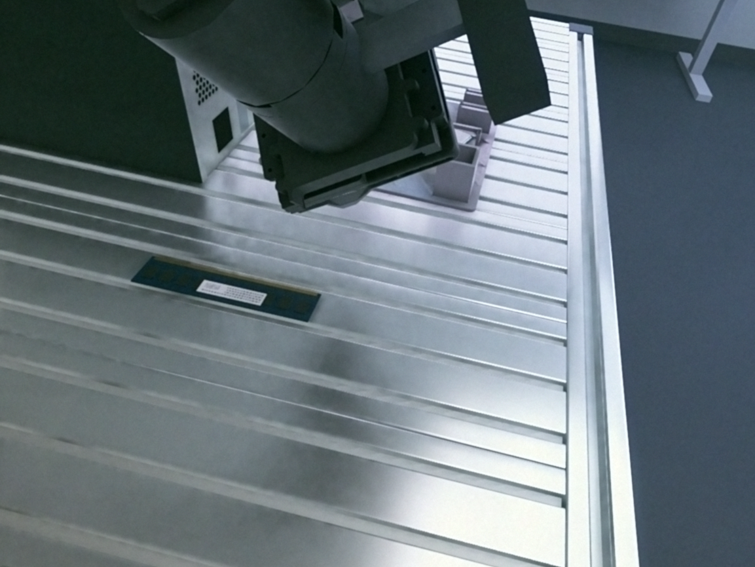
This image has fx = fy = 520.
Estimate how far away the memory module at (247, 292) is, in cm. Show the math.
Real size ~ 13.2 cm
Endpoints: (140, 268), (314, 308)
Size in the image = sqrt((314 - 140)**2 + (308 - 268)**2) = 179 px
Depth = focal length * real size / size in the image = 520 * 13.2 / 179 = 38.3 cm
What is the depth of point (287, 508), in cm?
28.1
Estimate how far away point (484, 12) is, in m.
0.207
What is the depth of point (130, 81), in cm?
41.2
